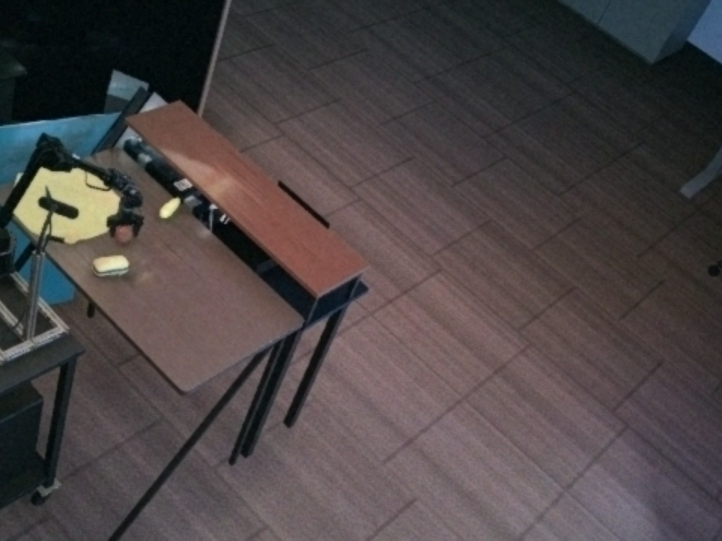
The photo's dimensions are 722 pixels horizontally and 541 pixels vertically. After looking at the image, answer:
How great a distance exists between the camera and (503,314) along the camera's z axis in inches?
162.63

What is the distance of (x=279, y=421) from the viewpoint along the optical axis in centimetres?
336.3

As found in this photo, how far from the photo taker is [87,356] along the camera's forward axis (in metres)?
3.298

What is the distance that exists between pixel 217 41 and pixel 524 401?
74.60 inches

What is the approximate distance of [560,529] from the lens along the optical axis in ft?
11.223

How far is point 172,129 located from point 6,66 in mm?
672

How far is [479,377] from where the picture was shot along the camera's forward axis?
3821 mm

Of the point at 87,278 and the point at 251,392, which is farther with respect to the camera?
the point at 251,392

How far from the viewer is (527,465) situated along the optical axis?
3582mm

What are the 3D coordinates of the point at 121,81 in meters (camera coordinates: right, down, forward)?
(-0.813, -0.640, 3.297)

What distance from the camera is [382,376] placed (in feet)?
12.022

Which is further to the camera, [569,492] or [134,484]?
[569,492]

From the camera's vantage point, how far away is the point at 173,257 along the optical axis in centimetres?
270.7

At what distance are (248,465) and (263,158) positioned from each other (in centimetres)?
163.3

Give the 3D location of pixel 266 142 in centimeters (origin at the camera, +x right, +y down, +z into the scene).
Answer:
(-43.0, -58.8, 445.7)

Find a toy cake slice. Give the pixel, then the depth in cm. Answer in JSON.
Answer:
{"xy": [104, 263], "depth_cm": 255.5}

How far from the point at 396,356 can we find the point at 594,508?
2.997ft

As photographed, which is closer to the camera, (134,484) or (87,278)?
(87,278)
